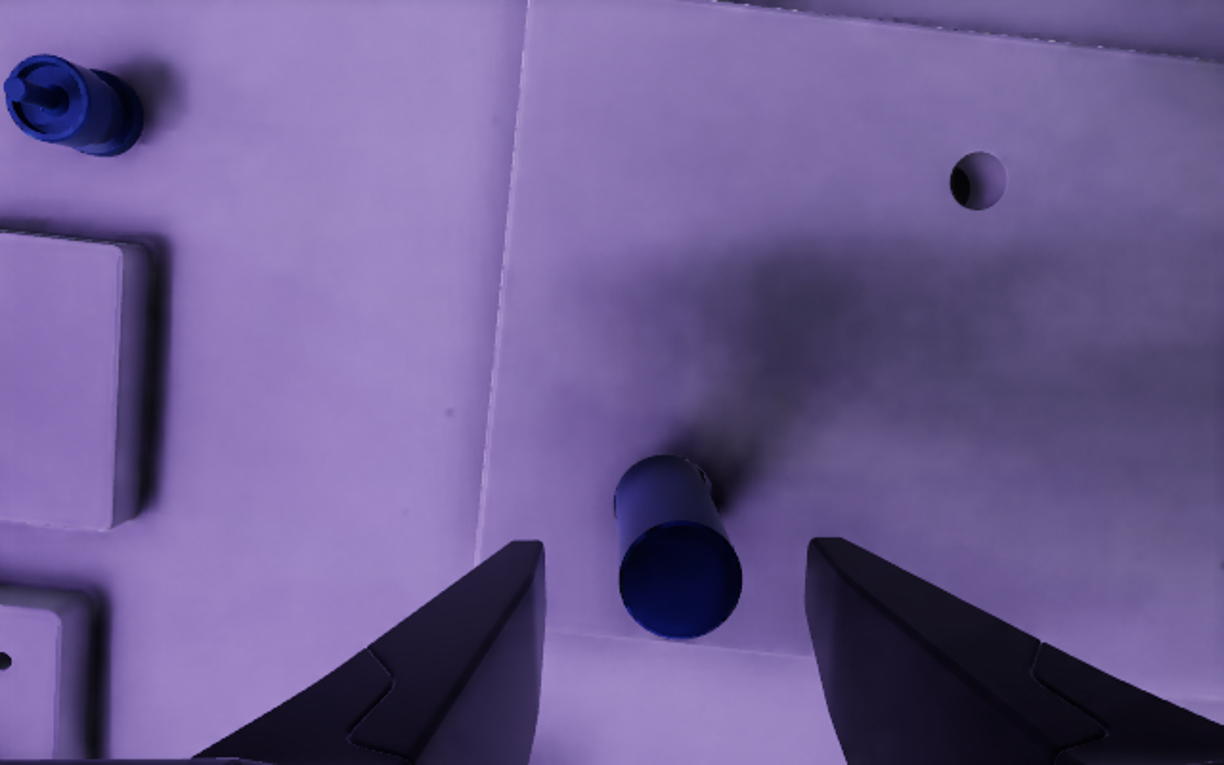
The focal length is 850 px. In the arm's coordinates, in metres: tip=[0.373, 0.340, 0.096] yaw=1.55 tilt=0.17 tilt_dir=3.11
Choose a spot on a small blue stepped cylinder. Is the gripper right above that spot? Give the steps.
Small blue stepped cylinder: pixel (62, 113)
Spot straight below the gripper: (655, 487)
Error right in the image ≈ -0.094 m
Error up in the image ≈ 0.065 m
Image right, in the arm's axes = (cos(yaw), sin(yaw)) = (cos(1.55), sin(1.55)) = (0.021, 1.000)
Image up, in the arm's axes = (-sin(yaw), cos(yaw)) = (-1.000, 0.021)
Move = error right × image right + error up × image up = -0.094 × (0.021, 1.000) + 0.065 × (-1.000, 0.021) = (-0.067, -0.093) m
Target = tip + move = (0.373, 0.340) + (-0.067, -0.093) = (0.306, 0.247) m
Distance to move = √((-0.067)² + (-0.093)²) = 0.115 m
Lined up (within 0.02 m)? 0.115 ≥ 0.02, so no
